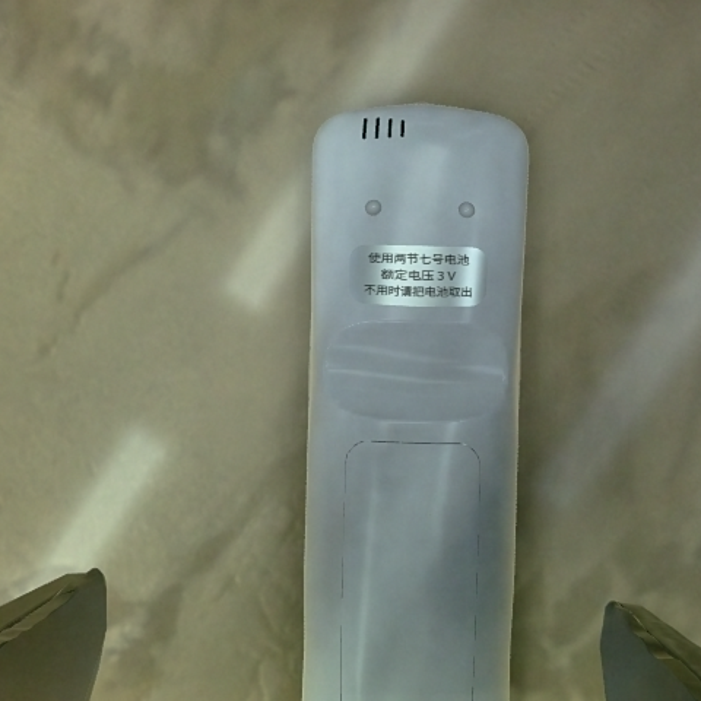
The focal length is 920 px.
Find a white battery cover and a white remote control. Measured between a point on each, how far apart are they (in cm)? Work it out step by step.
White battery cover: at (414, 565), depth ~ 18.5 cm
White remote control: at (405, 335), depth ~ 18.5 cm
Difference across the image ~ 4.7 cm
Depth difference = 18.5 - 18.5 = 0.0 cm
Distance = sqrt(difference across the image**2 + depth difference**2) = sqrt(4.7**2 + 0.0**2) = 4.7 cm
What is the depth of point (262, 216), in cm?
20.4
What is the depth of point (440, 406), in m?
0.187
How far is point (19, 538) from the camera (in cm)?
20.9
